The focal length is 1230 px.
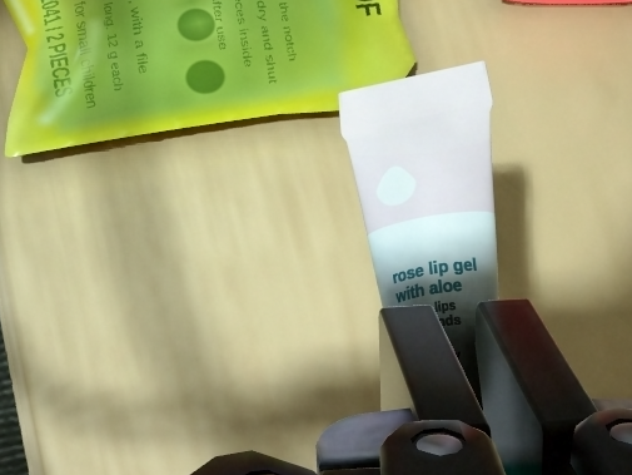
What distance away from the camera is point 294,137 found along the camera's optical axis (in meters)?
0.30

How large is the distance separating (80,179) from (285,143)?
49mm

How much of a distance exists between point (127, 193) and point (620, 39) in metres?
0.13

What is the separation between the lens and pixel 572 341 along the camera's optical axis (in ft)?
0.95

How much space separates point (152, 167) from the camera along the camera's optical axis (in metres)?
0.29

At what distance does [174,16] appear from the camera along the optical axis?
28.9 cm

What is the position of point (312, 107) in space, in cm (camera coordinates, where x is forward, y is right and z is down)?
(29.0, -0.1, -3.0)

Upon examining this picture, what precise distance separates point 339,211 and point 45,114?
0.07m

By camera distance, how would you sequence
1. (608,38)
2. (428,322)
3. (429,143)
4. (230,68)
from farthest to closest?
1. (608,38)
2. (230,68)
3. (429,143)
4. (428,322)

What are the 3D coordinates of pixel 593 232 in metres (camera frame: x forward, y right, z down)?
(0.297, 0.066, -0.001)

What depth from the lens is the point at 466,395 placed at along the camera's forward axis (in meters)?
0.14

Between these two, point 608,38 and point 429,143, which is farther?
point 608,38

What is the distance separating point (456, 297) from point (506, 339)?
0.02 m

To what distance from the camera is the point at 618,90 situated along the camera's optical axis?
1.015ft

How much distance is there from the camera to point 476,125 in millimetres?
187

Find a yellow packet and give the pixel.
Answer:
(134, 4)

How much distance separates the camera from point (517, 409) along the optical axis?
147 mm

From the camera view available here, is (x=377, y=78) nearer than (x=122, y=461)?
No
